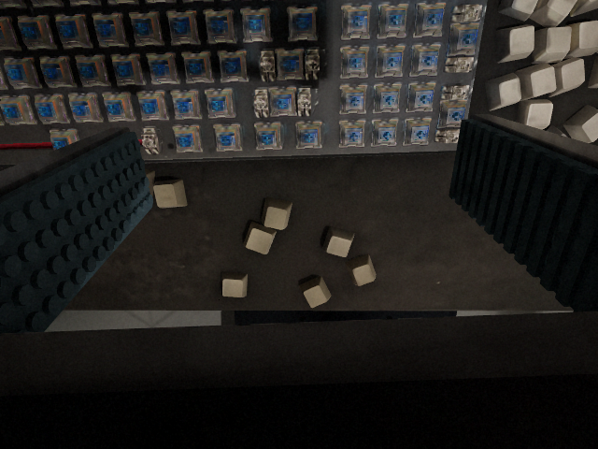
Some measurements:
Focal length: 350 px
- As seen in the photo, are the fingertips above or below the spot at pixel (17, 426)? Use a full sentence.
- The fingertips appear above the spot at pixel (17, 426) in the photo.
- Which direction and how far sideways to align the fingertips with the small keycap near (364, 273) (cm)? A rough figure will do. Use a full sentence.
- The side offset from the fingertips to the small keycap near (364, 273) works out to 5 cm to the right.
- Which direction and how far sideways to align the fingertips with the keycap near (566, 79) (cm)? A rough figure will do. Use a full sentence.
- The side offset from the fingertips to the keycap near (566, 79) works out to 16 cm to the right.
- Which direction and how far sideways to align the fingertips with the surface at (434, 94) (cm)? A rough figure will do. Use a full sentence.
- The side offset from the fingertips to the surface at (434, 94) works out to 8 cm to the right.
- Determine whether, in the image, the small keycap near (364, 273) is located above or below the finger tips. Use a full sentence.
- The small keycap near (364, 273) appears below the finger tips in the image.
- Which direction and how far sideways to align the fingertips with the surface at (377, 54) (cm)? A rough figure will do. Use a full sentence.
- The side offset from the fingertips to the surface at (377, 54) works out to 4 cm to the right.
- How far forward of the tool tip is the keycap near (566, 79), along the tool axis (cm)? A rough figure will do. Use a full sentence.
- To be level with the keycap near (566, 79), the gripper must still advance 12 cm.
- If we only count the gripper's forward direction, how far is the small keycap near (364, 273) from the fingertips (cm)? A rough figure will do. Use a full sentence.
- The fingertips would come level with the small keycap near (364, 273) after a forward move of 10 cm.
